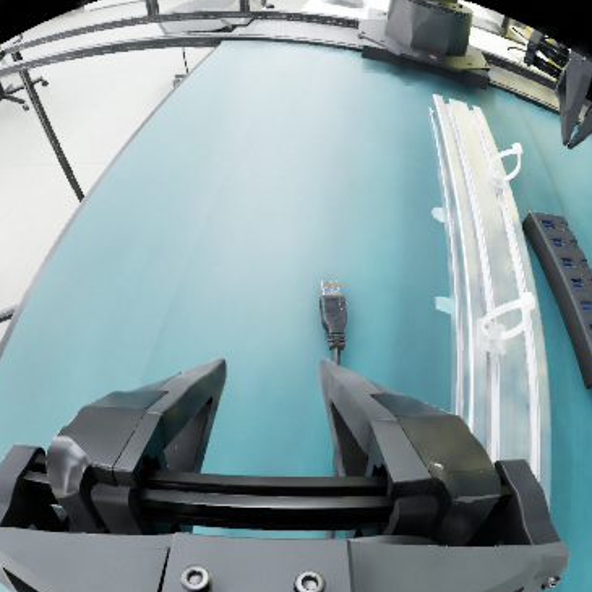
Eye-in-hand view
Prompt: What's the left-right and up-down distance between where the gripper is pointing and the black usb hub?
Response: right: 243 millimetres, then up: 17 millimetres

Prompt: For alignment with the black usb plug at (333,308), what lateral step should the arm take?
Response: right: 36 millimetres

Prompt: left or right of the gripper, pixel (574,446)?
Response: right

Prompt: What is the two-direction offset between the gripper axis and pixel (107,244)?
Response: left: 135 millimetres, then up: 23 millimetres

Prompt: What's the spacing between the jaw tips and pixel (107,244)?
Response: roughly 195 millimetres

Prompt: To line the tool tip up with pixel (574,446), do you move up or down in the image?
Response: down

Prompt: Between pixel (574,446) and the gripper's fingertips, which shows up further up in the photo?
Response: the gripper's fingertips

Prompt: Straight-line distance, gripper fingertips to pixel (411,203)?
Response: roughly 218 millimetres

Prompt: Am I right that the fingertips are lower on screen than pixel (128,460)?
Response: no

